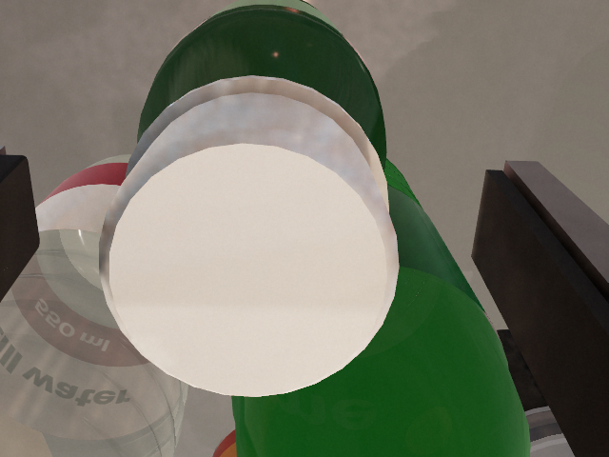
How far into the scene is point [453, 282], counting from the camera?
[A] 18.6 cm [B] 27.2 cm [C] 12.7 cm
C
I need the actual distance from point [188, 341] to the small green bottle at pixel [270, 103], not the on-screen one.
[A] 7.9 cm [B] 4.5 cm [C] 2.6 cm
C
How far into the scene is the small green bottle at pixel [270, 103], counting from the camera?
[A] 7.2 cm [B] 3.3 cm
A
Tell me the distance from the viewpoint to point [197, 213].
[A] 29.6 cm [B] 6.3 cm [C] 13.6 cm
B
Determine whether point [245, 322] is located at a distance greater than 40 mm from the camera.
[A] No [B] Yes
B
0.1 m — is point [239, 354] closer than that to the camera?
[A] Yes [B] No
A
